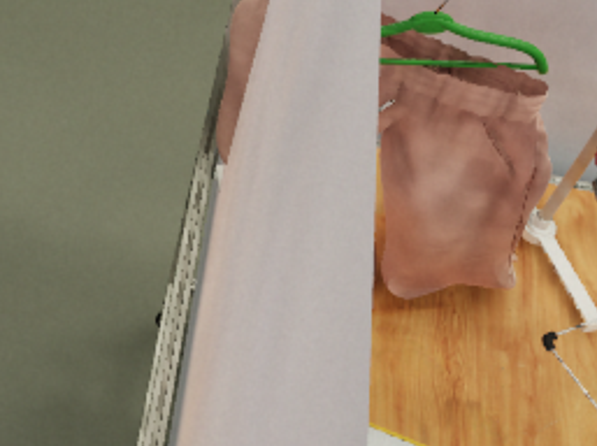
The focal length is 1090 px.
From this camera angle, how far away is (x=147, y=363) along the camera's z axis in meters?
2.324

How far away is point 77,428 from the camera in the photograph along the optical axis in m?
2.193

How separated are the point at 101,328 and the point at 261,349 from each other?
1.676 metres

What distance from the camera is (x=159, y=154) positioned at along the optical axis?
2697 mm

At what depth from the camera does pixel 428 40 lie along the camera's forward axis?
4.340 feet

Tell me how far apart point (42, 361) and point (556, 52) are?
3.986ft

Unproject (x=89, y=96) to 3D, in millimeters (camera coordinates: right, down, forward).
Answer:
(-540, -328, 2764)

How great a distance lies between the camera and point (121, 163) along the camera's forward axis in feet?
8.695

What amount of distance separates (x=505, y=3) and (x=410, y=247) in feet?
1.350

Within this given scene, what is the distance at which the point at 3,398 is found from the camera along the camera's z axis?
2192 millimetres

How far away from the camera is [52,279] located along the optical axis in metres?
2.396

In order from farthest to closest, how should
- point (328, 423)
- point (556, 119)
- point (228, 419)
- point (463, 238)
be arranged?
point (556, 119), point (463, 238), point (228, 419), point (328, 423)

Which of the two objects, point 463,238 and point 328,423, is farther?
point 463,238

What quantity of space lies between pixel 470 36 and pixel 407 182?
23.3 cm

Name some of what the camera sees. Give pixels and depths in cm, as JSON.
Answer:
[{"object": "green hanger", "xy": [419, 24], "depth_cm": 124.1}, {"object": "pink cloth garment", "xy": [451, 175], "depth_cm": 139.2}]

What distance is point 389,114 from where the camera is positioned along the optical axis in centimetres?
138.7

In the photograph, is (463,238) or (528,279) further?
(528,279)

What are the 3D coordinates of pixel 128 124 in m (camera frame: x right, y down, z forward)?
(-0.432, -0.252, 2.736)
